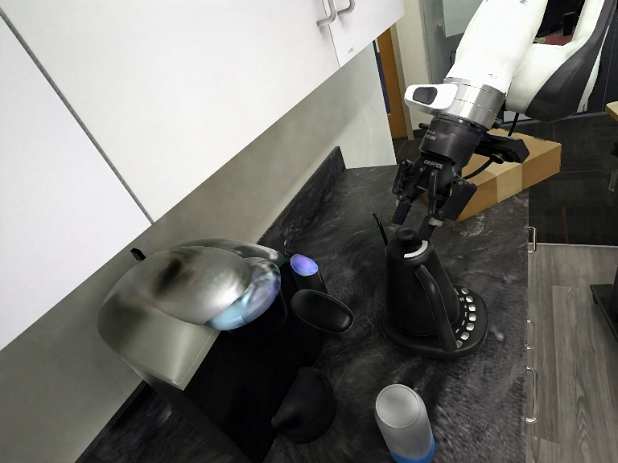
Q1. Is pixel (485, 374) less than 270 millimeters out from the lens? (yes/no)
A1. No

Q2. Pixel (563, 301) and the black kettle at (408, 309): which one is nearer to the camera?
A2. The black kettle at (408, 309)

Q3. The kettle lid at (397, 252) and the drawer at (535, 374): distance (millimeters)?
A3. 381 millimeters

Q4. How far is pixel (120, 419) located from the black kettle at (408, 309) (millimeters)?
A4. 541 millimeters

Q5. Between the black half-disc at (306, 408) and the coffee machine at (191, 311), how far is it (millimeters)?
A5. 277 millimeters

